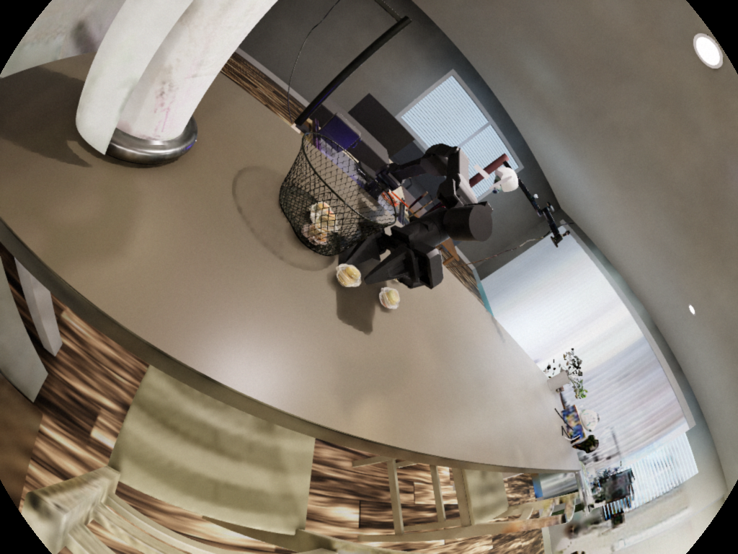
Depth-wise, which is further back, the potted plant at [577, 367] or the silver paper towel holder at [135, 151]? The potted plant.
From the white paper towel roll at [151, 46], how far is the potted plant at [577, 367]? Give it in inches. 78.5in.
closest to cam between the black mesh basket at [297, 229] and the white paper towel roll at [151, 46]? The white paper towel roll.
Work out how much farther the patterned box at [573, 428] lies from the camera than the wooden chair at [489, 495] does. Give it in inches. 14.9in.
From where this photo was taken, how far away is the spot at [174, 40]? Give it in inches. 6.7in.
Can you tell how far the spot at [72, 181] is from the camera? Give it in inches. 6.8in.
